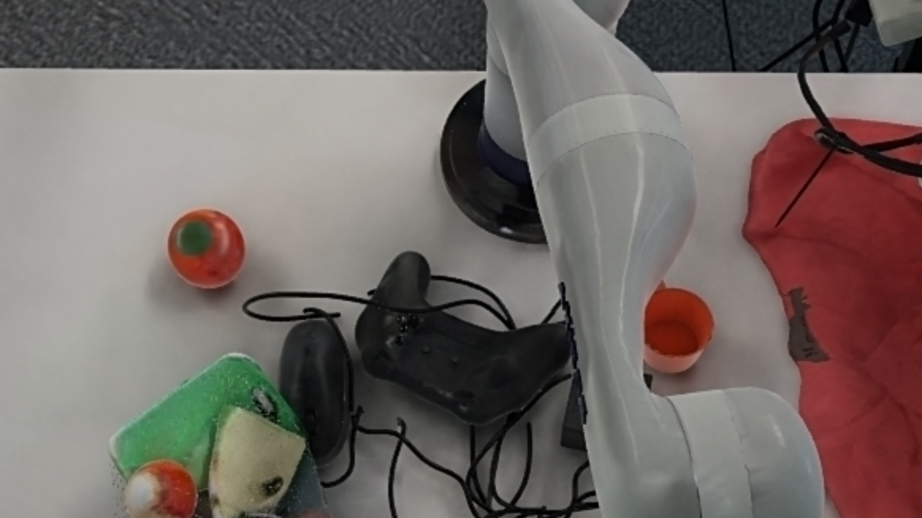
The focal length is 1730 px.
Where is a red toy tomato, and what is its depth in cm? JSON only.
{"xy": [213, 262], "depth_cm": 131.4}
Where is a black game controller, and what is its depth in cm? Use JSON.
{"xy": [400, 344], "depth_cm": 127.1}
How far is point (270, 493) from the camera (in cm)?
119.8
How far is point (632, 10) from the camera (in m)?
2.39
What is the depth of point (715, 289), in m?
1.34
